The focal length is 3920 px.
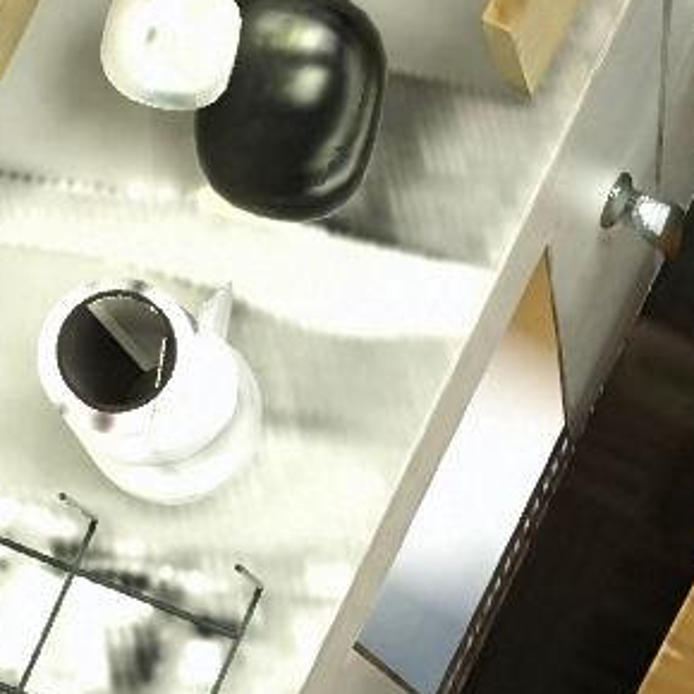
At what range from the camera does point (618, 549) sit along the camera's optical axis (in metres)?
2.588

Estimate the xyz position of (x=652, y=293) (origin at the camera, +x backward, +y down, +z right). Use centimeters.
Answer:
(-260.7, -3.6, 20.3)

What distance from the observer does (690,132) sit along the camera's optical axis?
7.294 ft

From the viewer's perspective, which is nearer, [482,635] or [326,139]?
[326,139]

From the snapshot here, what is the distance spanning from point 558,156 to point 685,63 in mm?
410

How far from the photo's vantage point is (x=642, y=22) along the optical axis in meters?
1.650

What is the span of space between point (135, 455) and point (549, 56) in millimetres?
255

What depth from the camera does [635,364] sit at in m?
2.602

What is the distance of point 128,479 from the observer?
1462 millimetres

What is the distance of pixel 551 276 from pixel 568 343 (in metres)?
0.279

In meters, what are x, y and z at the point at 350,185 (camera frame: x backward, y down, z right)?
(-1.494, -0.062, 0.001)

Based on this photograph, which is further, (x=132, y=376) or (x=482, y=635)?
(x=482, y=635)

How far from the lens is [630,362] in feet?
8.539

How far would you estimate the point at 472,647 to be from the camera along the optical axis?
245.6 centimetres

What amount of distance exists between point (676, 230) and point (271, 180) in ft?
1.540

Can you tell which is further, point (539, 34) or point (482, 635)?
point (482, 635)

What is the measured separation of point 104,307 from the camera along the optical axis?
53.37 inches
